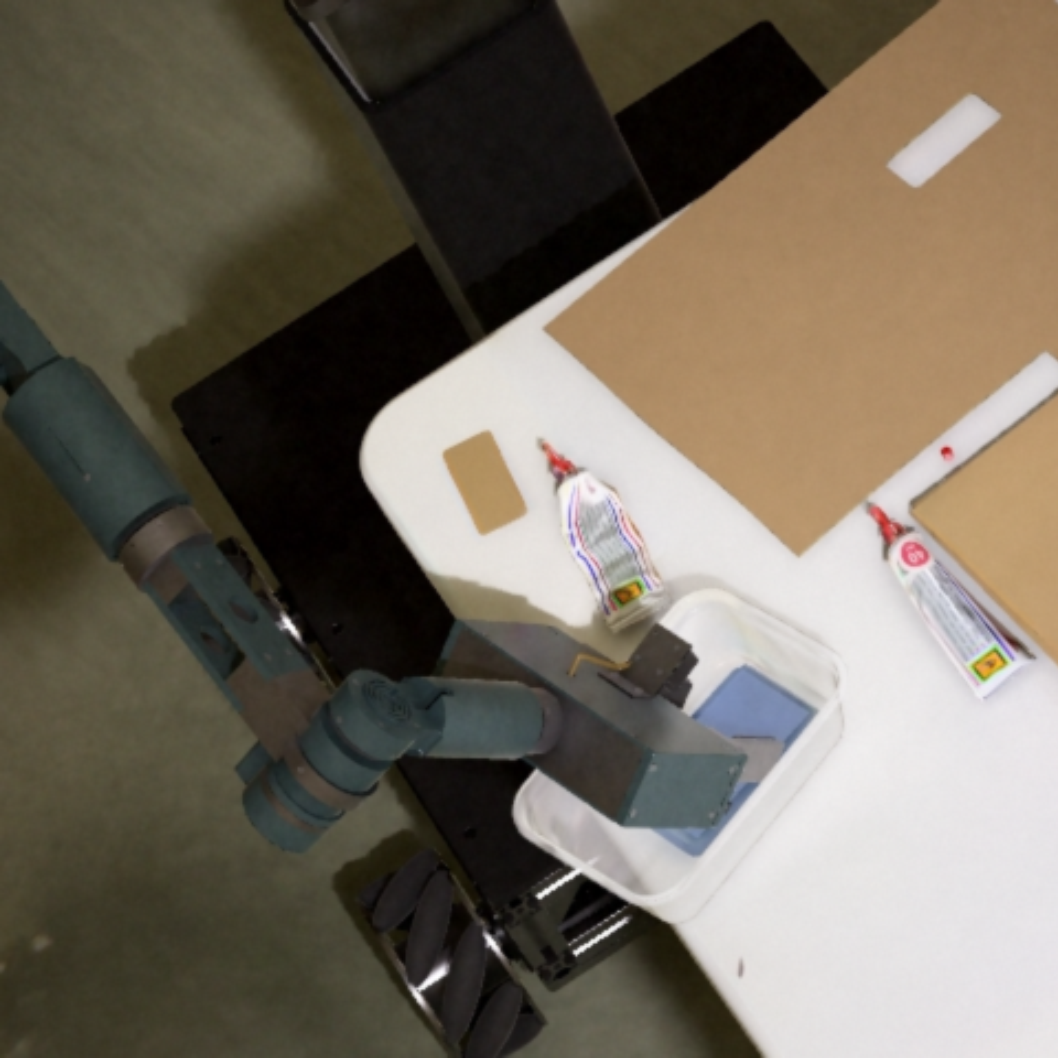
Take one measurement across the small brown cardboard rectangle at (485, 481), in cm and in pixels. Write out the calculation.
Actual span ≈ 3.2 cm
Edge pixels: (460, 494), (508, 470)
Apparent span = √((508 − 460)² + (494 − 470)²) = 54 px
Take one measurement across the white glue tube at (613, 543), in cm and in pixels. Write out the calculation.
Actual span ≈ 4.0 cm
Edge pixels: (575, 563), (637, 531)
Apparent span = √((637 − 575)² + (563 − 531)²) = 70 px
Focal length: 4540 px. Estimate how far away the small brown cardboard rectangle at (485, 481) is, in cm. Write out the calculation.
Distance from the camera = focal length × actual span / apparent span = 4540 × 3.2 / 54 = 269.0 cm
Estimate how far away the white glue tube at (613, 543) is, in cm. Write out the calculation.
Distance from the camera = focal length × actual span / apparent span = 4540 × 4.0 / 70 = 259.4 cm
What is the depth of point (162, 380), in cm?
382.0
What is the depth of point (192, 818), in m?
3.554
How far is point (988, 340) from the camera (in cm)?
261.2
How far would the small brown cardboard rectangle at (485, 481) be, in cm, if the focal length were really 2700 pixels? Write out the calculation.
Distance from the camera = focal length × actual span / apparent span = 2700 × 3.2 / 54 = 160.0 cm
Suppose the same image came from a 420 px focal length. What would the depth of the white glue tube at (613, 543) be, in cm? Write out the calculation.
Distance from the camera = focal length × actual span / apparent span = 420 × 4.0 / 70 = 24.0 cm
